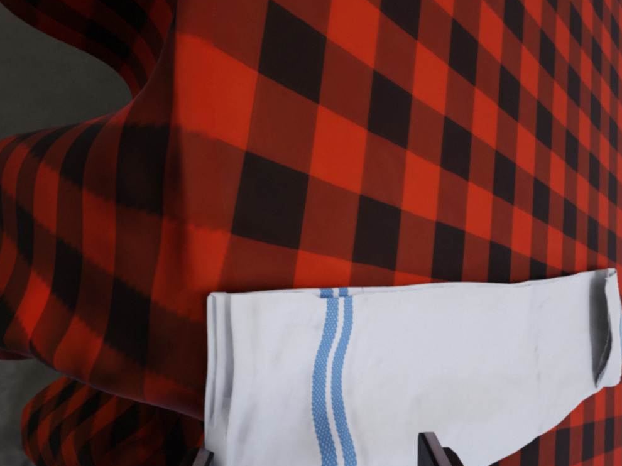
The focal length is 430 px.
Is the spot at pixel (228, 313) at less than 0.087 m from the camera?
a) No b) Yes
a
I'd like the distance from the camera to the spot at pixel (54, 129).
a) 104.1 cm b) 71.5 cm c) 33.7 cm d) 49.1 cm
c
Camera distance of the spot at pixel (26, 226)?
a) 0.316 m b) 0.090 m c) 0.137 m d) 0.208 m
a
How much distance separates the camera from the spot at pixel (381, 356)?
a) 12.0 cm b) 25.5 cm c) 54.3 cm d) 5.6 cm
b
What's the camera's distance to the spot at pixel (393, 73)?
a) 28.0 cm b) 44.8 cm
a
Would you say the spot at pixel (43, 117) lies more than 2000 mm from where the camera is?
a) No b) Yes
a
